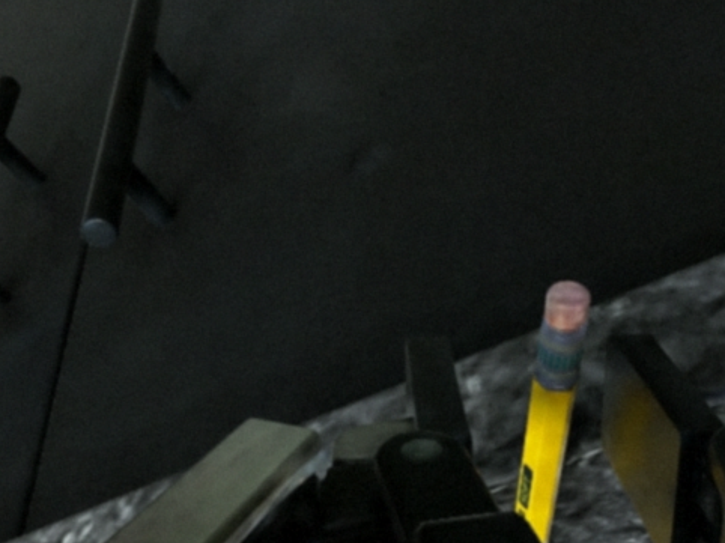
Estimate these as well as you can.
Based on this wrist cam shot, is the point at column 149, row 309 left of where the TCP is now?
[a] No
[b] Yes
[b]
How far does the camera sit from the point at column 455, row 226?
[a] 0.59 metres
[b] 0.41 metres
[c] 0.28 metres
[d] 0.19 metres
[c]
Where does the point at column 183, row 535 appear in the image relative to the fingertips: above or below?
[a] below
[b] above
[a]
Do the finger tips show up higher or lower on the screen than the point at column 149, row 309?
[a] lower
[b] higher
[a]
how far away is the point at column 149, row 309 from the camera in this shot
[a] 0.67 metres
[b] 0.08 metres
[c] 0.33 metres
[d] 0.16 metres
[c]
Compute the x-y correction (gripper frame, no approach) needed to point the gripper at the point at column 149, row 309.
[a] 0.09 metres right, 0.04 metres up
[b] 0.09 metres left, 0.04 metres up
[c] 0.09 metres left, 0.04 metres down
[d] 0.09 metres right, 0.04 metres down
[c]
